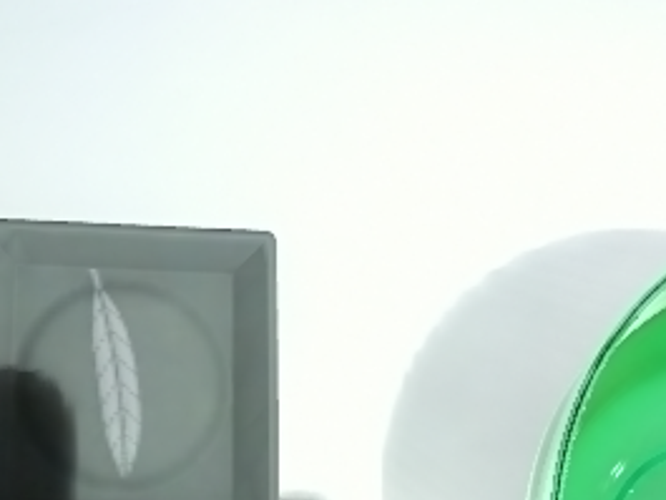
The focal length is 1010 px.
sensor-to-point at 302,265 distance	29.4 cm
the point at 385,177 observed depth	30.5 cm
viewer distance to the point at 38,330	17.3 cm
